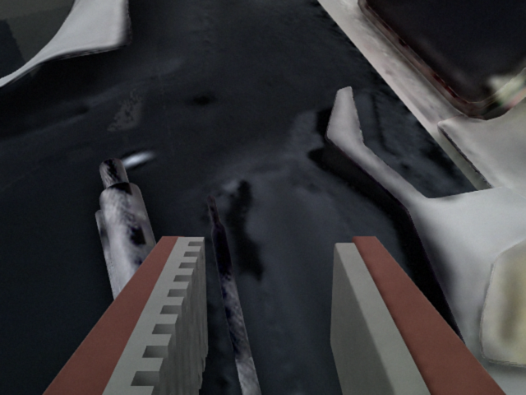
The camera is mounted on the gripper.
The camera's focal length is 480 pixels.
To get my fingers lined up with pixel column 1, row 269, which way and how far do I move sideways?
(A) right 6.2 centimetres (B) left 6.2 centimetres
B
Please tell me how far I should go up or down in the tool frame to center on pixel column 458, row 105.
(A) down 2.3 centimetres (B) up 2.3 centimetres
B
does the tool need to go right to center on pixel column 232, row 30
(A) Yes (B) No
B
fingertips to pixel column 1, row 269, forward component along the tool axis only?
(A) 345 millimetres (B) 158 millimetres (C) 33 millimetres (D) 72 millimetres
C
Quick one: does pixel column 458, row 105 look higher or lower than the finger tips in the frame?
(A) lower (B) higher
B
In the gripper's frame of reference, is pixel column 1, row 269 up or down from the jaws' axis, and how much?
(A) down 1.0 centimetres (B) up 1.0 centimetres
A
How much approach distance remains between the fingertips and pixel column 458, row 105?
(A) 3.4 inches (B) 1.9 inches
A
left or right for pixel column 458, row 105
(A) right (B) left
A
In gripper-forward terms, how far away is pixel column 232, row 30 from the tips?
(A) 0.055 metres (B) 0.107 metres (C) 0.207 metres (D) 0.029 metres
B
